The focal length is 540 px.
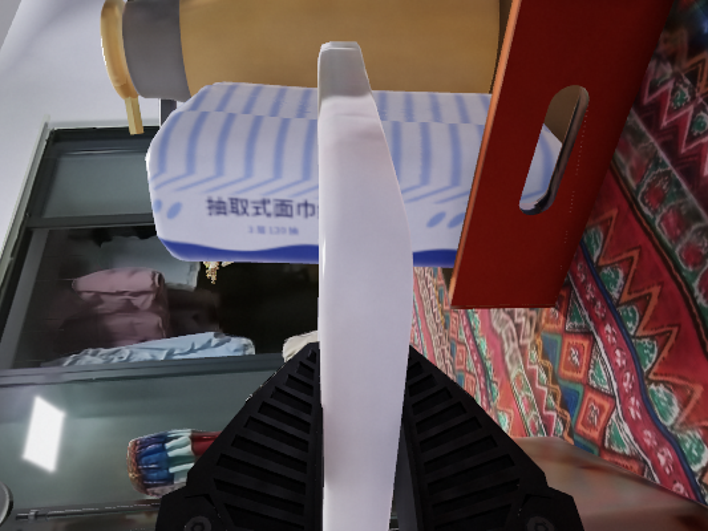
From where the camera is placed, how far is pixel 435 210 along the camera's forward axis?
1.020ft

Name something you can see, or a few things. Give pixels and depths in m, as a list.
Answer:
- red cardboard box (517, 251): 0.309 m

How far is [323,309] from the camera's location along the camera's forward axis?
9.9cm

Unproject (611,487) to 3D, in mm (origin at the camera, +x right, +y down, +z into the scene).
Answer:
(112, 97, 242)

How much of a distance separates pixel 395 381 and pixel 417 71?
1.134ft

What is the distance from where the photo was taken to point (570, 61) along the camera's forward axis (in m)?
0.24

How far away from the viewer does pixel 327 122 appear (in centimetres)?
14.1

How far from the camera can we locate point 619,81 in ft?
0.81

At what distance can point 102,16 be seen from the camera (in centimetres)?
39.4

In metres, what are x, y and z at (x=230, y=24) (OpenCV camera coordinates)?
(-0.088, -0.172, 0.384)

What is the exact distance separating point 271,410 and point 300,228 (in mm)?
212

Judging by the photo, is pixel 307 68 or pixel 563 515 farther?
pixel 307 68

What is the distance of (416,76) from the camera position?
40.8cm

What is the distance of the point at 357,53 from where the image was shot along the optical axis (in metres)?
0.20

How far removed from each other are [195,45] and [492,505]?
0.39 m

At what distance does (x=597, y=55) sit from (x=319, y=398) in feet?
0.66

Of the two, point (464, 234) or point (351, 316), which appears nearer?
point (351, 316)

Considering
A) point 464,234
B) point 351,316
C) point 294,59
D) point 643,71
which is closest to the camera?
point 351,316
